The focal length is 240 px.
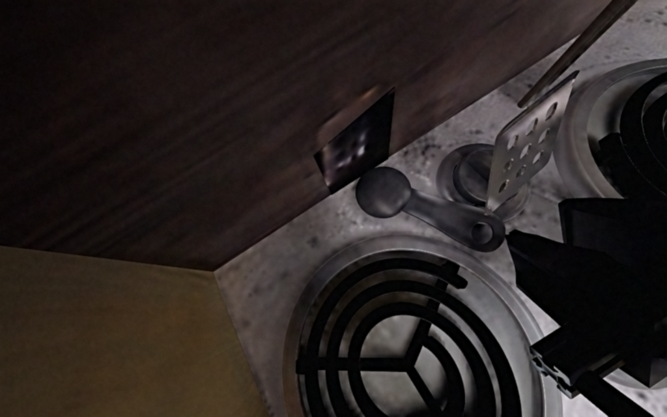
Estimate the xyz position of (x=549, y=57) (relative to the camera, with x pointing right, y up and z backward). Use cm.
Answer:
(15.8, 11.1, -17.7)

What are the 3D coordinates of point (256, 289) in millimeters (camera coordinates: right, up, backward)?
(-49, -52, -154)

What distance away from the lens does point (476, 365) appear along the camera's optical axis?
0.110m

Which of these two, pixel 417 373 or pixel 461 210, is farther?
pixel 461 210

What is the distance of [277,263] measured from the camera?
158 millimetres

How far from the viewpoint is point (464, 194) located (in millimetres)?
146

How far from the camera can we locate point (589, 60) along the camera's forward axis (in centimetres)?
17.2

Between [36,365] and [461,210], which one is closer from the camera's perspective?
[36,365]

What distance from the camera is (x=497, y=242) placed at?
135mm

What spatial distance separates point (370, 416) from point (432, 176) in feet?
0.444

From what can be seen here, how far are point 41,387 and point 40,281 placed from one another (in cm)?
3.0

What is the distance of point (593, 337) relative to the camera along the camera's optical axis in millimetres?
70

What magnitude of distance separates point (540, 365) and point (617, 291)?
30 millimetres

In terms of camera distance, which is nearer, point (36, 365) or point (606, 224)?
point (36, 365)

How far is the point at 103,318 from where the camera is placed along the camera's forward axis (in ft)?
0.273

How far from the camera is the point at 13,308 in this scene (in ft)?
0.211

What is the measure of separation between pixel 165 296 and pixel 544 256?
0.159 metres
